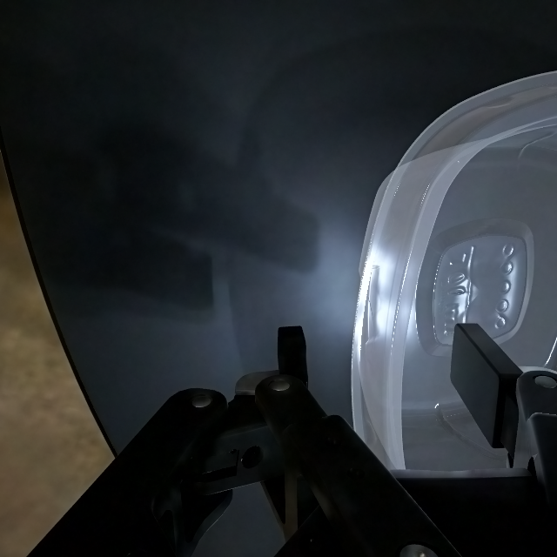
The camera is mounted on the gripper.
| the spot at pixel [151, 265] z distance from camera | 177 millimetres |
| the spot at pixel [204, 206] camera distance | 177 millimetres |
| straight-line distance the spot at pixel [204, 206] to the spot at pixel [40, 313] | 828 millimetres |
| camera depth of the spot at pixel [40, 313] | 897 millimetres |
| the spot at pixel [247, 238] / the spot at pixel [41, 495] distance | 1032 millimetres |
